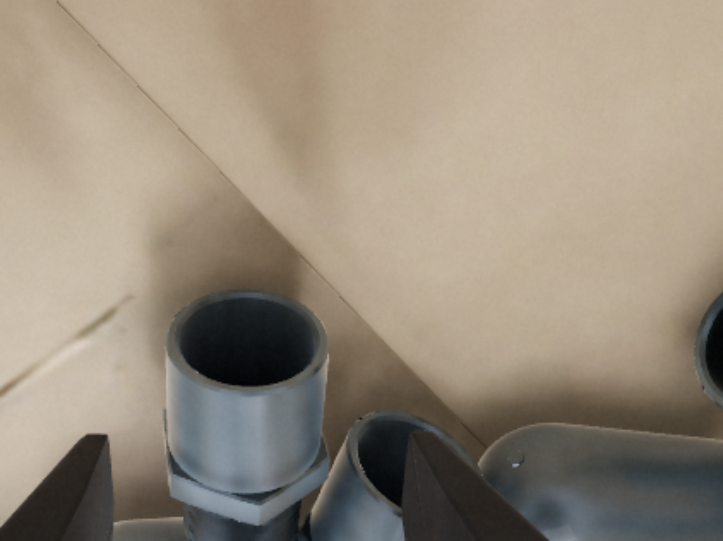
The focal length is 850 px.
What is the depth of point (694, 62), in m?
0.126
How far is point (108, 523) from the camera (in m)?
0.105
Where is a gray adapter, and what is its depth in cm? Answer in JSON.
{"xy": [276, 362], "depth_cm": 14.6}
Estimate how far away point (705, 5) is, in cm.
12.2
